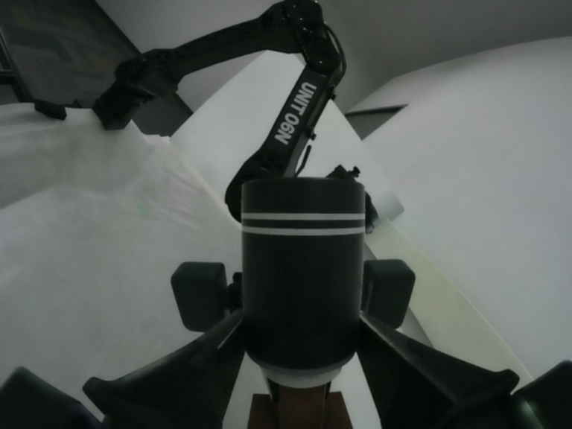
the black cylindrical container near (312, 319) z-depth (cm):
8.0
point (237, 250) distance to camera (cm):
69.4
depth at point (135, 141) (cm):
46.9
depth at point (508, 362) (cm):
25.4
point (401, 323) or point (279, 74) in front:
point (401, 323)
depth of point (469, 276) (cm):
49.6
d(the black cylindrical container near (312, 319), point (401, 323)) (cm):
14.5
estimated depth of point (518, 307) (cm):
33.3
